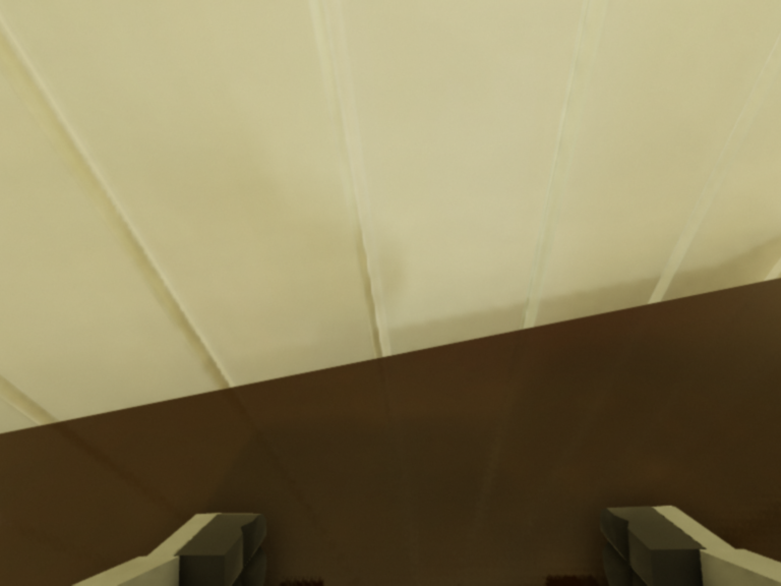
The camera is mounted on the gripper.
Tell me how much farther the gripper must advance to line up with pixel (308, 563). Use a full sentence.
Answer: Measured along the approach axis, the fingertips are short of pixel (308, 563) by 19 mm.
In the wrist cam view, is pixel (164, 388) up or down from where the gripper points, and by how much? Use a full sentence.
Answer: According to the wrist camera, pixel (164, 388) sits relative to the claw's center line at 18 mm up.
Along the approach axis only, how far from the fingertips to pixel (33, 355)? Use a full sentence.
Answer: The gripper's remaining advance to be level with pixel (33, 355) is 57 mm.
With 50 mm more along my pointing direction, would I still be short of pixel (164, 388)? Reply YES or NO.
Answer: YES
I need to center on pixel (164, 388). Shift left or right? Use a full sentence.
Answer: To bring the tool in line with pixel (164, 388), nudge it left.
Can you confirm the jaws are lined up with pixel (308, 563) to within 20 mm? Reply YES or NO.
Answer: NO
Based on the wrist camera, what up or down move of the end effector aligns it with pixel (33, 355)? Use a full sentence.
Answer: In the gripper's frame, pixel (33, 355) sits relative to its pointing line, up or down, at 36 mm up.
